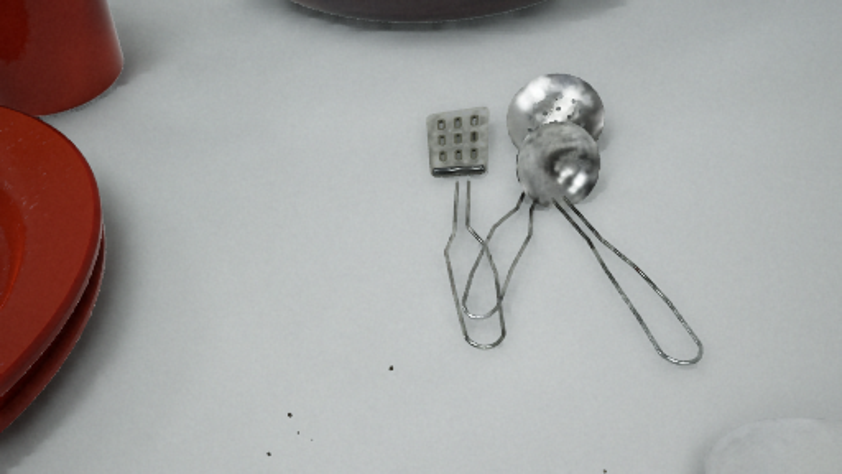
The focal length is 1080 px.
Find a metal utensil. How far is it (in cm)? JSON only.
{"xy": [434, 132], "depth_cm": 52.2}
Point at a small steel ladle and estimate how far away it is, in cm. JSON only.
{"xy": [556, 181], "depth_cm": 48.7}
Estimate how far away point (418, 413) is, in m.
0.403
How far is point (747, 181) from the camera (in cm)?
48.6
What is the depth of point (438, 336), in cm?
43.1
